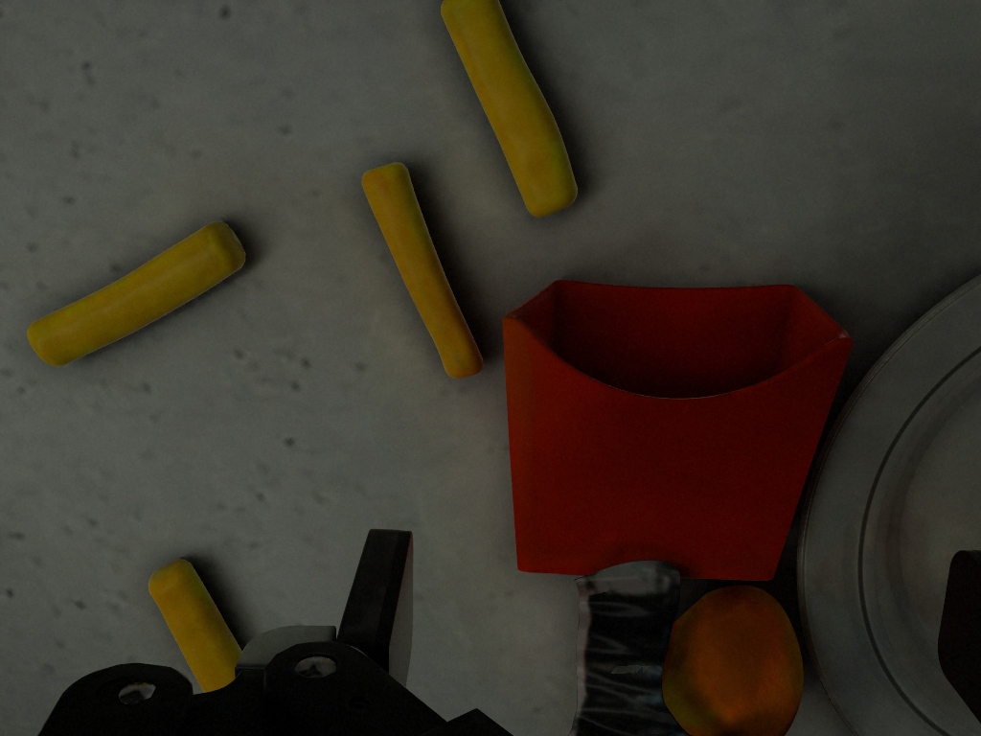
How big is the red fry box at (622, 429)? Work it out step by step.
True size ≈ 6.7 cm
Edge pixels: (508, 427), (821, 433)
Size in pixels = √((821 - 508)² + (433 - 427)²) = 313 px
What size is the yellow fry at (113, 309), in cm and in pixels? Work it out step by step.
True size ≈ 5.5 cm
Edge pixels: (36, 353), (239, 239)
Size in pixels = √((239 - 36)² + (353 - 239)²) = 233 px
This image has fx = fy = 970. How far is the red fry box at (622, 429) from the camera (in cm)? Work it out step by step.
Depth = focal length · true size / size in pixels = 970 · 6.7 / 313 = 20.8 cm
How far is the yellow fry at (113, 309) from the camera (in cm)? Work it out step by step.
Depth = focal length · true size / size in pixels = 970 · 5.5 / 233 = 22.9 cm
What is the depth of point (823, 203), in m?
0.230
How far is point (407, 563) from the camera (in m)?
0.143
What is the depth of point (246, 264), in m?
0.236
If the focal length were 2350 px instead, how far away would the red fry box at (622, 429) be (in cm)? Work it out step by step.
Depth = focal length · true size / size in pixels = 2350 · 6.7 / 313 = 50.3 cm
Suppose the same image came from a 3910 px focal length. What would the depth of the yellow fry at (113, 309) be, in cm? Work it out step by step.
Depth = focal length · true size / size in pixels = 3910 · 5.5 / 233 = 92.3 cm
